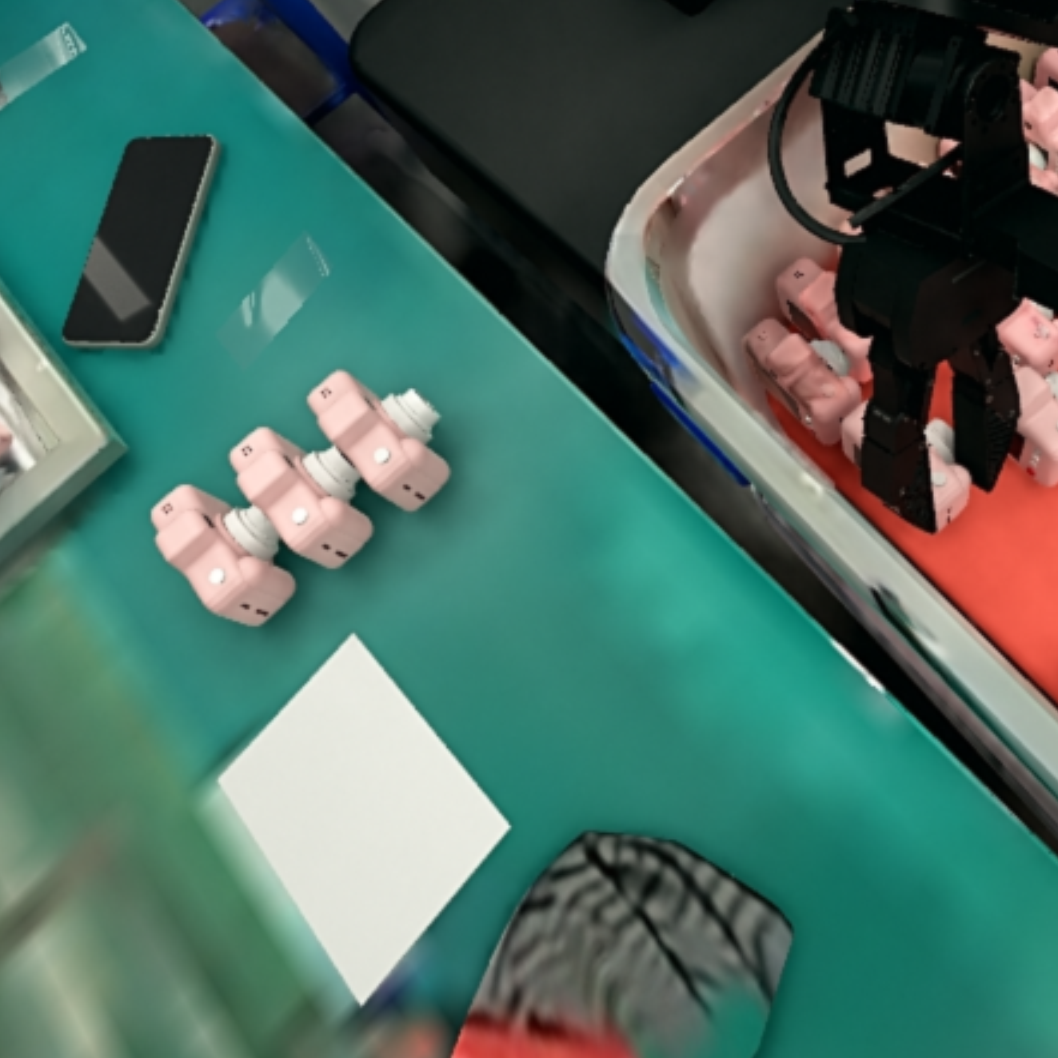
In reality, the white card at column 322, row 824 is 0.107 metres wide.
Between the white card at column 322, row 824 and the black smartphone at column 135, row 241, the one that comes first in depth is the white card.
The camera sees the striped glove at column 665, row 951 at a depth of 0.533 metres.
